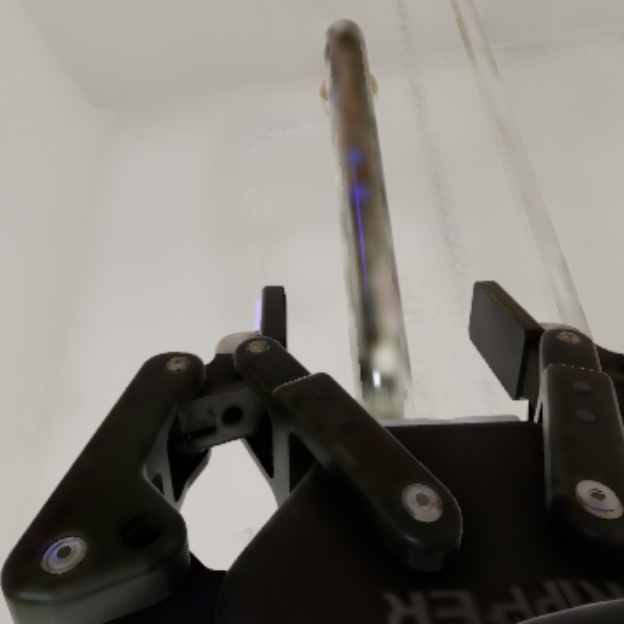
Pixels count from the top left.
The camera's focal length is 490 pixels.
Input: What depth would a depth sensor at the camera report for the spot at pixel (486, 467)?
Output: 8.9 cm
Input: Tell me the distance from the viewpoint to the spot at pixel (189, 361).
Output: 11.3 cm
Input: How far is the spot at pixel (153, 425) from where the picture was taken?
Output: 9.4 cm
